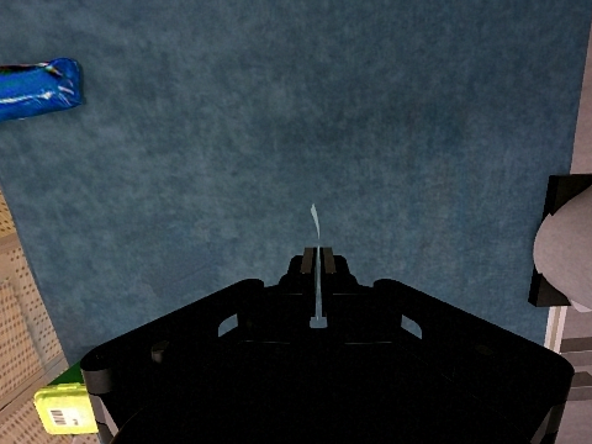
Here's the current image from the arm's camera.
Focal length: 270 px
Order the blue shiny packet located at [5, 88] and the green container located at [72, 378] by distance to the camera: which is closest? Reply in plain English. It looks like the blue shiny packet is nearer.
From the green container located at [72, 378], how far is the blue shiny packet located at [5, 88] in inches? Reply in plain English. It comes to 14.2 inches.
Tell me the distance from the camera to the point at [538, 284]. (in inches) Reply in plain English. 13.2 inches from the camera.
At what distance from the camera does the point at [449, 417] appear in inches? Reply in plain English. Roughly 2.1 inches.
